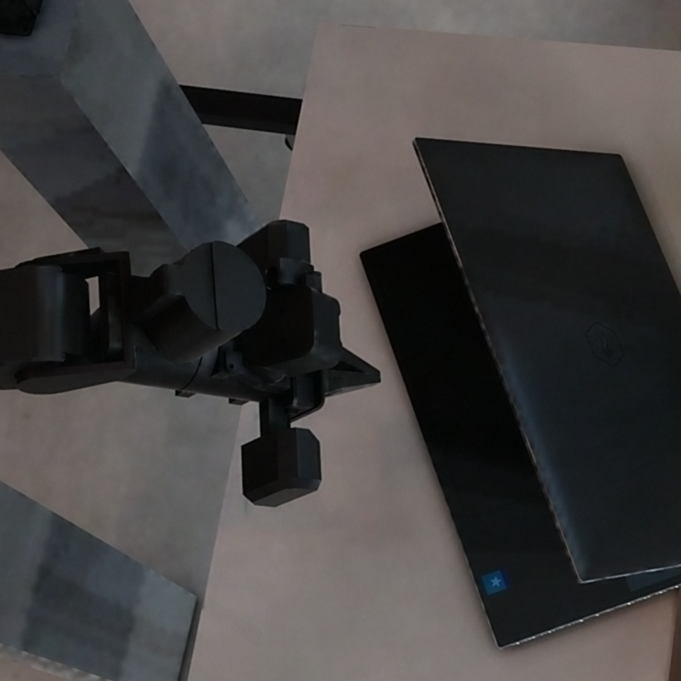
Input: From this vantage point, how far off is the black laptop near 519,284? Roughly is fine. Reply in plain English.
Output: Relative to the camera, the black laptop near 519,284 sits at a depth of 4 feet.
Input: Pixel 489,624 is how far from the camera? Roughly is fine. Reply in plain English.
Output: The camera sees pixel 489,624 at a depth of 4 feet.
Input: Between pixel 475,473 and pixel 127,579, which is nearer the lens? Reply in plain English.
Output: Between pixel 127,579 and pixel 475,473, the one that comes first in depth is pixel 475,473.
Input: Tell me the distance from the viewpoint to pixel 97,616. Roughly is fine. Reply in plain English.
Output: Seen from the camera, pixel 97,616 lies at a depth of 6 feet.
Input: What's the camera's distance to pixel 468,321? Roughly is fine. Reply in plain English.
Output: The estimated depth of pixel 468,321 from the camera is 5 feet.
